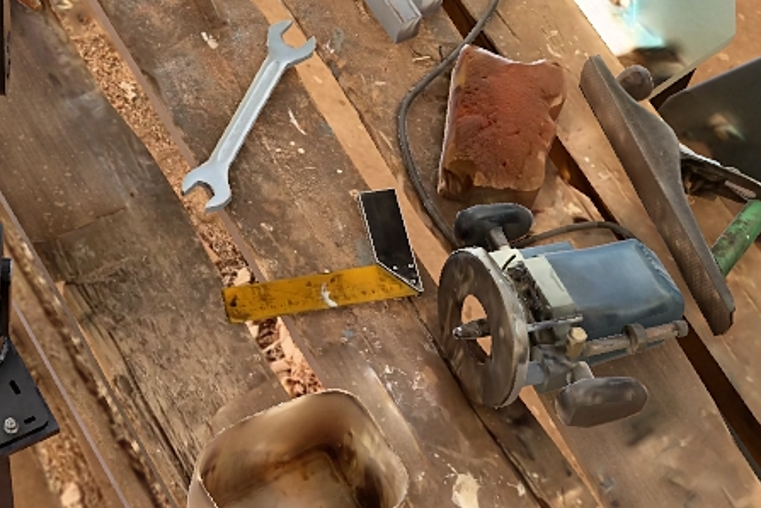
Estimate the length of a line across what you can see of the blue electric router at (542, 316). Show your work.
Real size ≈ 22.6 cm
Endpoints: (437, 289), (656, 346)
Size in pixels = √((656 - 437)² + (346 - 289)²) = 226 px
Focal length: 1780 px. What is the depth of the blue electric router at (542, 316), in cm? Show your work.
Distance = focal length · real size / size in pixels = 1780 · 22.6 / 226 = 178.0 cm
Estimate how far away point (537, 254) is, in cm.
172.5
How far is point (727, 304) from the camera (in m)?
1.79
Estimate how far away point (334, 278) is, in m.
1.77
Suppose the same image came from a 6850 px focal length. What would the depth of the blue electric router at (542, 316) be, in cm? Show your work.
Distance = focal length · real size / size in pixels = 6850 · 22.6 / 226 = 685.0 cm
